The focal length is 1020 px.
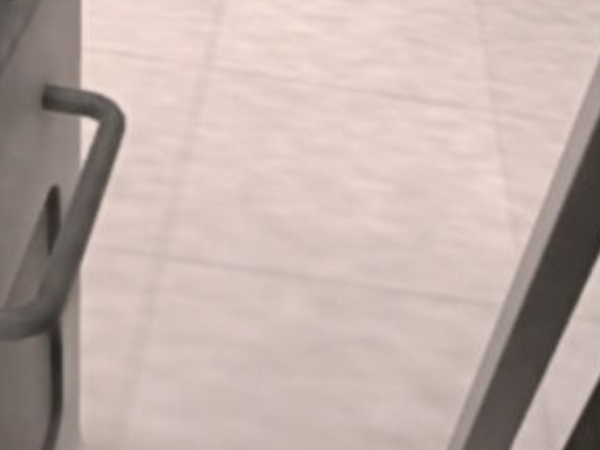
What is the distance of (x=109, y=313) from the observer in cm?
77.2

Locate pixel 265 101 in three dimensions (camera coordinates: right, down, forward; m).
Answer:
(-0.035, -0.125, 1.039)

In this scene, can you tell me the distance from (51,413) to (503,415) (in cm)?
28.5

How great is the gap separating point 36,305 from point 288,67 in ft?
2.801

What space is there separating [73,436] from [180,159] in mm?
444

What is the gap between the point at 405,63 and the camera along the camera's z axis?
3.744ft

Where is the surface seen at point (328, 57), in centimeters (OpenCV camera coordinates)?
(3.0, -18.3, 112.7)

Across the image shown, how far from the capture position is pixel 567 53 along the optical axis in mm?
1217

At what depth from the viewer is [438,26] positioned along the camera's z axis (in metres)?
1.223

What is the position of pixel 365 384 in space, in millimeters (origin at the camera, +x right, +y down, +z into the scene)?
(49, 119, 754)

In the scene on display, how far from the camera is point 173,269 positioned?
0.822m

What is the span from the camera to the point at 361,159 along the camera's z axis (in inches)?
38.73

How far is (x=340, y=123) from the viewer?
40.42 inches

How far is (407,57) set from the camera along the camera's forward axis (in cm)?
115.3

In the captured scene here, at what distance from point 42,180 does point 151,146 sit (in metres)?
0.588

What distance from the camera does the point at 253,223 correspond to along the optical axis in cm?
88.3
